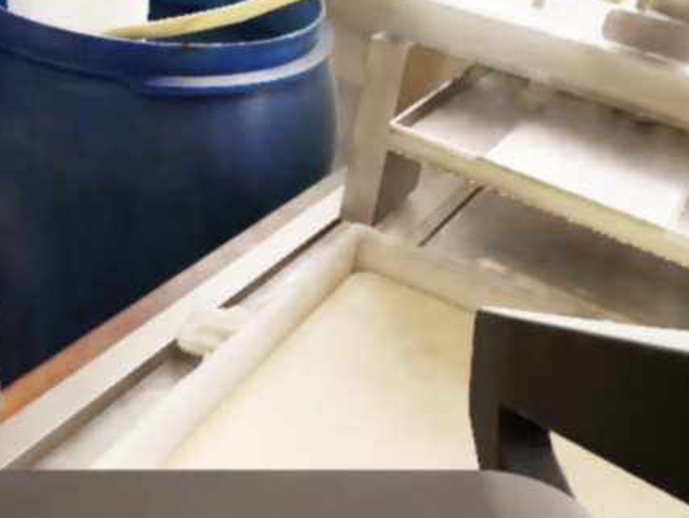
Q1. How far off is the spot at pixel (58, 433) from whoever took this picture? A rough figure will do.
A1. Depth: 0.69 metres.

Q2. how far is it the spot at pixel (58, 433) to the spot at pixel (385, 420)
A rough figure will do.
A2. I get 0.25 metres.

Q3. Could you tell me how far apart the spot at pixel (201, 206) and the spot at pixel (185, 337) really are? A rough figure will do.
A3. That's roughly 0.33 metres.

